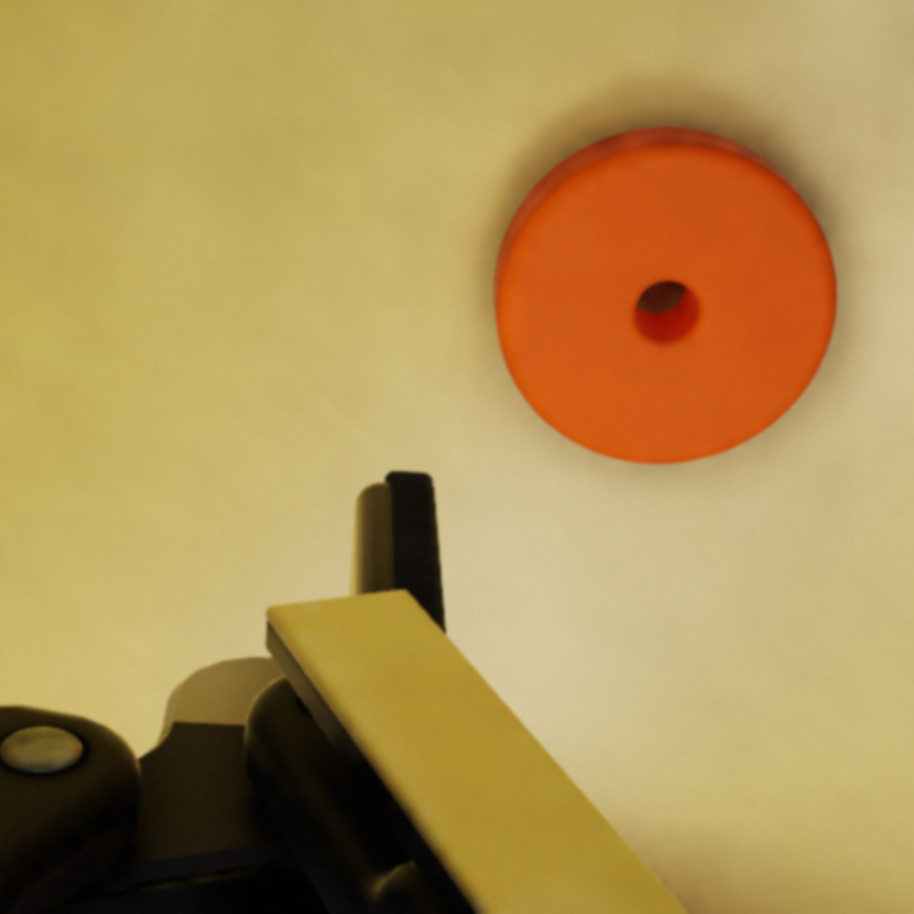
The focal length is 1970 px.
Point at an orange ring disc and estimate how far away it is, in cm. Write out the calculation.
Location: (691, 200)
Edges: (520, 390), (805, 201)
Span in pixels = √((805 - 520)² + (390 - 201)²) = 342 px
Physical span ≈ 3.6 cm
Depth = focal length × physical span / span in pixels = 1970 × 3.6 / 342 = 20.7 cm
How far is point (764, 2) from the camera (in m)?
0.209
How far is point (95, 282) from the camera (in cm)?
22.4
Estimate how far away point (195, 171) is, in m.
0.219
